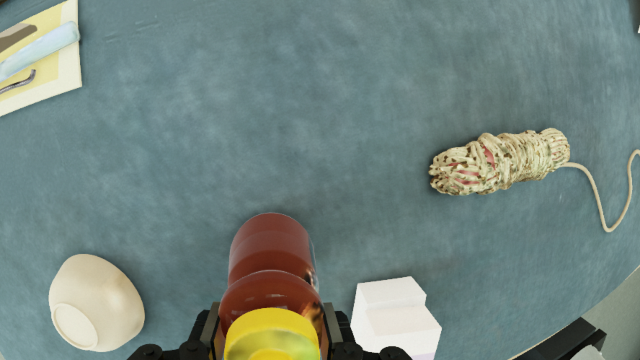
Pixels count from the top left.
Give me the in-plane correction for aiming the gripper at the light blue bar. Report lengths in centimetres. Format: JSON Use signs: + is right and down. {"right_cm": -23.4, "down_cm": -19.0}
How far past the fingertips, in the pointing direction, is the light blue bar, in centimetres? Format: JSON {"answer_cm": 10.3}
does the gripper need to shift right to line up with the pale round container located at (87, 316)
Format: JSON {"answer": false}
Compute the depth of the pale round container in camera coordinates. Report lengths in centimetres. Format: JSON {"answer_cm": 22.7}
